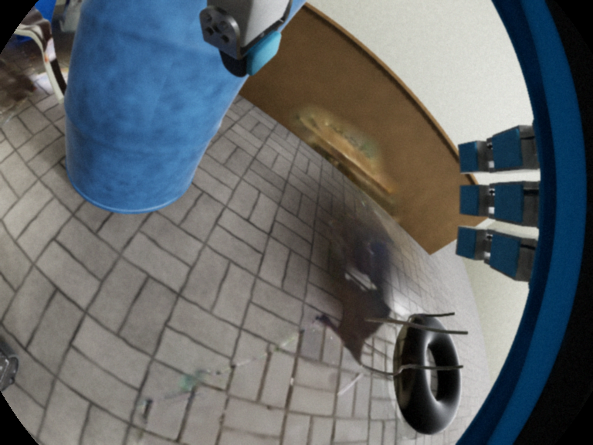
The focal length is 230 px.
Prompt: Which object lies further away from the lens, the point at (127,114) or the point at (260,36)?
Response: The point at (127,114)

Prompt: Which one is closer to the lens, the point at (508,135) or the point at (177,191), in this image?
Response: The point at (508,135)

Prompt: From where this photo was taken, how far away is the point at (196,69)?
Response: 15 inches

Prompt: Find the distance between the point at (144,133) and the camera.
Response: 18 inches

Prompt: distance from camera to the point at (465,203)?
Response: 6 inches

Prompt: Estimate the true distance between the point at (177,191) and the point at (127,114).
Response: 16 inches

